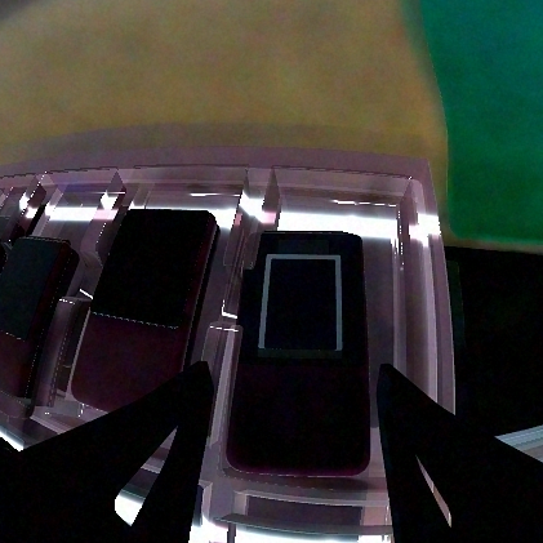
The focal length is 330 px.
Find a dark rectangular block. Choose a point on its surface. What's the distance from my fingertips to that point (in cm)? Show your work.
Where the fingertips would meet: at (293, 378), depth ≈ 10.0 cm
Dark rectangular block: at (283, 403), depth ≈ 10.9 cm
Ahead = object depth - fingertip depth = 10.9 - 10.0 = 0.9 cm
Right of the fingertips ≈ -0.4 cm
Down from the fingertips ≈ 1.4 cm
Distance = sqrt(ahead^2 + right^2 + down^2) = sqrt(0.9^2 + (-0.4)^2 + 1.4^2) = 1.7 cm
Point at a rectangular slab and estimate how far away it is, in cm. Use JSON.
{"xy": [151, 276], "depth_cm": 13.3}
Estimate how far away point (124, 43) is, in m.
0.15
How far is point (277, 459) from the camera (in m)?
0.10
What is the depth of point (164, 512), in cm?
6.3
